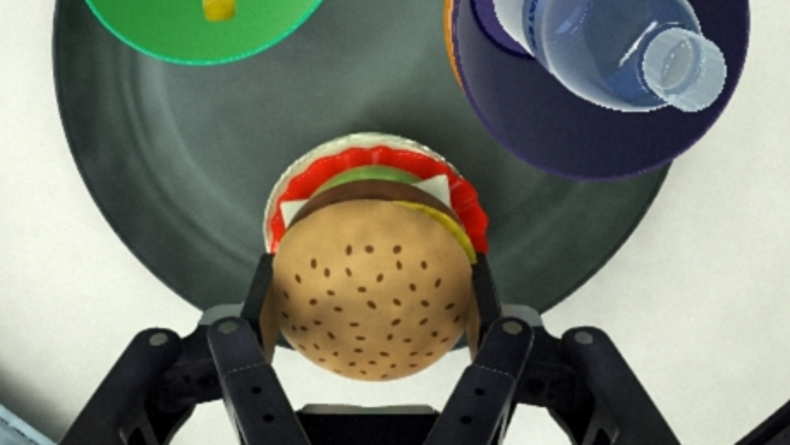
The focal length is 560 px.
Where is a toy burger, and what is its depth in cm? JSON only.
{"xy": [380, 217], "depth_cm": 15.8}
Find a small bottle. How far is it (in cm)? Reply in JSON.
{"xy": [610, 42], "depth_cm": 10.2}
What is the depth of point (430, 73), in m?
0.220
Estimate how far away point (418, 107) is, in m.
0.226
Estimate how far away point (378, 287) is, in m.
0.156
